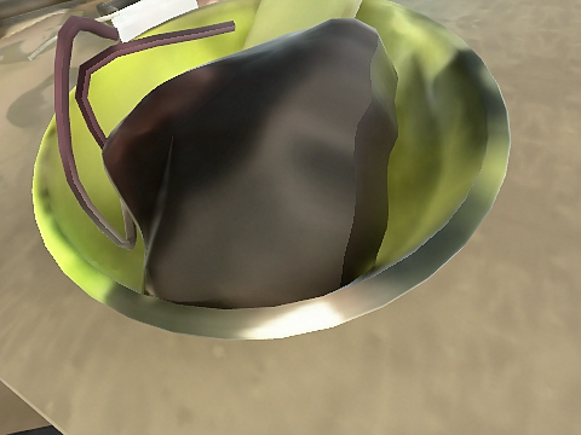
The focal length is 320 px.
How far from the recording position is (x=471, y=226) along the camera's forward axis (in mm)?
95

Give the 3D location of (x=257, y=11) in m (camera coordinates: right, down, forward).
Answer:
(-0.019, -0.116, 0.178)

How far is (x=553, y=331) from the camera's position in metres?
0.15

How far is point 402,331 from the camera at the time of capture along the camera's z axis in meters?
0.15

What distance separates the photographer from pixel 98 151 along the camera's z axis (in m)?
0.15

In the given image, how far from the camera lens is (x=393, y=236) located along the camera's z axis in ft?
0.48

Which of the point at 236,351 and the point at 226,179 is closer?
the point at 226,179

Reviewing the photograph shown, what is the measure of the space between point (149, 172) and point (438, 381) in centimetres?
14.4

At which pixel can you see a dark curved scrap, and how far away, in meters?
(210, 206), 0.086 meters

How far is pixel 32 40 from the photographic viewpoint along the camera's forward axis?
351mm

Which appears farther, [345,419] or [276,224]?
[345,419]

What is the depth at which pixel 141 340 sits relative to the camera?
0.524 feet

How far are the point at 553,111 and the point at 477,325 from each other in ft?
0.52

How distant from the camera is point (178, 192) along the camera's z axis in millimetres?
85

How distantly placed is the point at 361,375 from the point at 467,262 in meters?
0.08

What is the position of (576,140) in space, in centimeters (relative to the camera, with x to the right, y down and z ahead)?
(17.0, -4.6, 20.5)

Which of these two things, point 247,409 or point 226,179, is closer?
point 226,179

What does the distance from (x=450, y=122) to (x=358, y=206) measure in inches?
2.54
